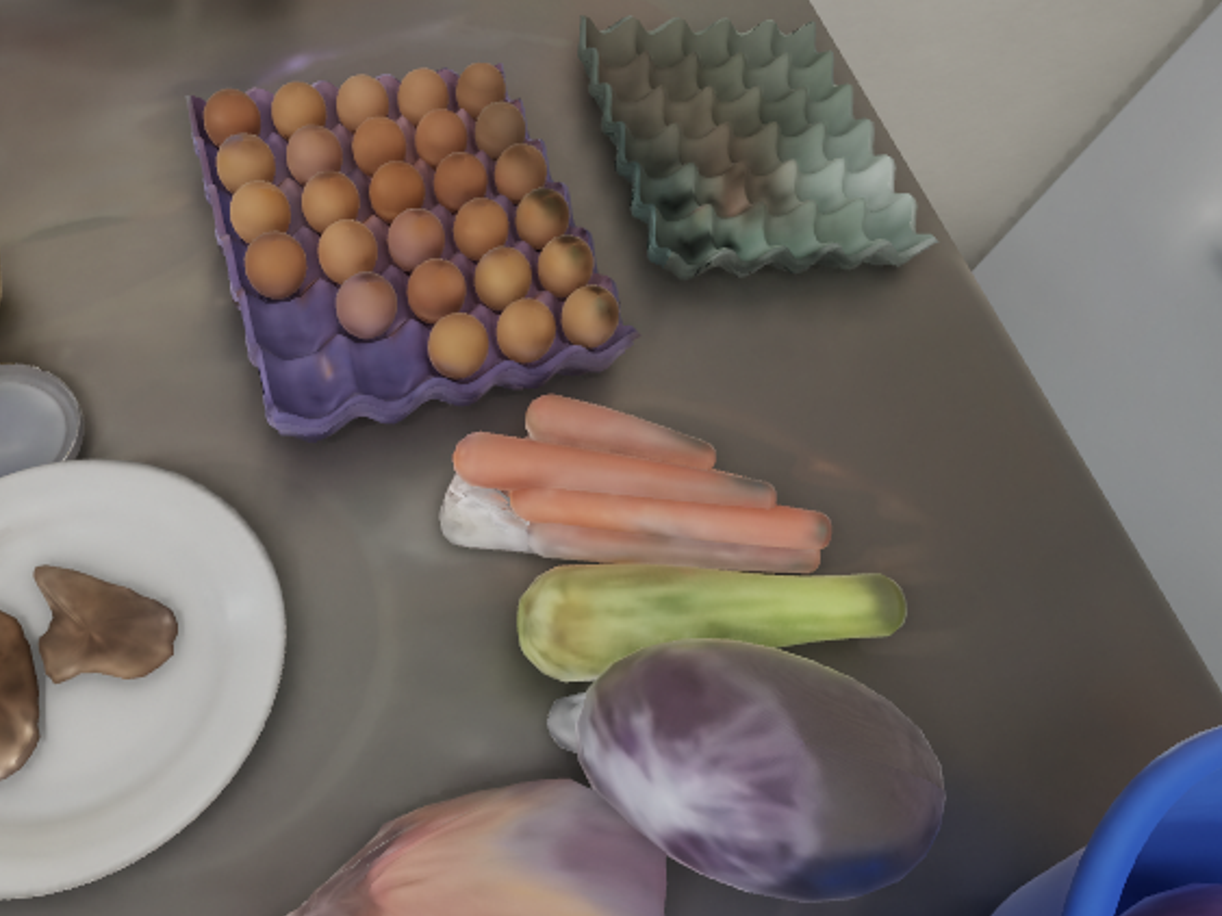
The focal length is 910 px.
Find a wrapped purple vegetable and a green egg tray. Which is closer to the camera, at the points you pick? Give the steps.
Wrapped purple vegetable: pixel (708, 789), depth: about 46.0 cm
Green egg tray: pixel (754, 159), depth: about 85.8 cm
Depths: 46.0 < 85.8
Answer: wrapped purple vegetable
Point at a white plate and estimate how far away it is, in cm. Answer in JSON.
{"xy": [161, 545], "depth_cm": 56.1}
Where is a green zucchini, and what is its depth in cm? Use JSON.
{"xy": [695, 602], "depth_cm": 55.0}
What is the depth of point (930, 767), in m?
0.494
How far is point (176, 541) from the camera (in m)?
0.560
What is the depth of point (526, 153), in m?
0.709
